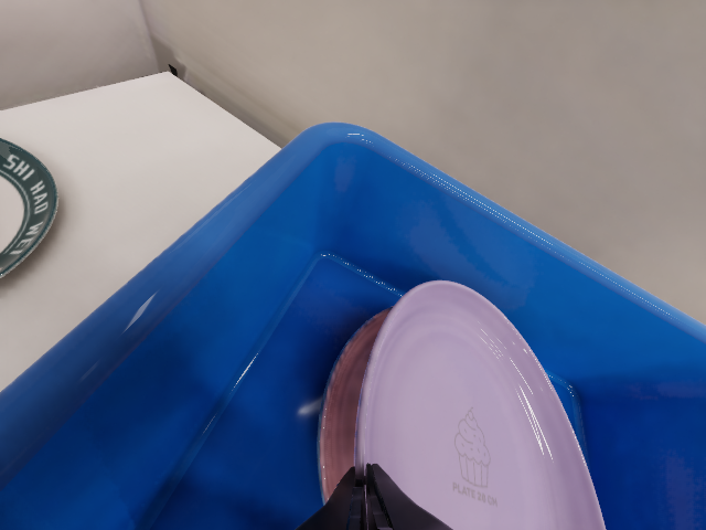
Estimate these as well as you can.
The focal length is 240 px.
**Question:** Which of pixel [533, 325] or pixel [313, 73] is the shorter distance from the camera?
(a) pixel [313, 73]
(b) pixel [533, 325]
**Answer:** (b)

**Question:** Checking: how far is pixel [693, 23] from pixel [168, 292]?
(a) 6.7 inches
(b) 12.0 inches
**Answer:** (b)

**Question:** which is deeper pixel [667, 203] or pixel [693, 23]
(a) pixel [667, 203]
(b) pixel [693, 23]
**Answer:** (a)

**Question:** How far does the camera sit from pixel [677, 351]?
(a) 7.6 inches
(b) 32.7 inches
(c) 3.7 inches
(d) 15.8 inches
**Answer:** (a)

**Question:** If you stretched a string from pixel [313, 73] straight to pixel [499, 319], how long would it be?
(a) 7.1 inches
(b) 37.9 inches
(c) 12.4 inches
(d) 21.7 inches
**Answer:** (c)

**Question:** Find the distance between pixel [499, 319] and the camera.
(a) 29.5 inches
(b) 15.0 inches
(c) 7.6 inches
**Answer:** (c)

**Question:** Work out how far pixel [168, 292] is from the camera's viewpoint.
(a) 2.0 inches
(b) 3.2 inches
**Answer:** (b)

